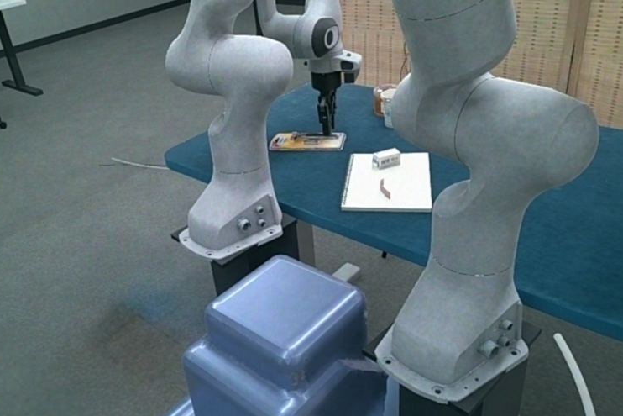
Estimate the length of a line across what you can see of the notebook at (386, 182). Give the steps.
True size ≈ 18.5 cm
Opposite edges: (344, 182), (429, 182)
Apparent size = 429 − 344 = 85 px
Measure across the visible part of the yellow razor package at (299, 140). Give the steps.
True size ≈ 19.5 cm
Opposite edges: (272, 140), (344, 142)
Apparent size = √((344 − 272)² + (142 − 140)²) = 72 px
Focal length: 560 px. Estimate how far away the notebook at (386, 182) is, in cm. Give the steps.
Distance from the camera = focal length × true size ÷ apparent size = 560 × 18.5 ÷ 85 = 121.9 cm
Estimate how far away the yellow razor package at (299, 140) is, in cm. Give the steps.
Distance from the camera = focal length × true size ÷ apparent size = 560 × 19.5 ÷ 72 = 151.7 cm
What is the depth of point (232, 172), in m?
1.079
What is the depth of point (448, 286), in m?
0.765
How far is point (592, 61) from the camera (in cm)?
177.8
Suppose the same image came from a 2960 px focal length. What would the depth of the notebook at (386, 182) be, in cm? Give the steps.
Distance from the camera = focal length × true size ÷ apparent size = 2960 × 18.5 ÷ 85 = 644.2 cm
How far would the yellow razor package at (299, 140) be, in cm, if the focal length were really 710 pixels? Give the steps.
Distance from the camera = focal length × true size ÷ apparent size = 710 × 19.5 ÷ 72 = 192.3 cm
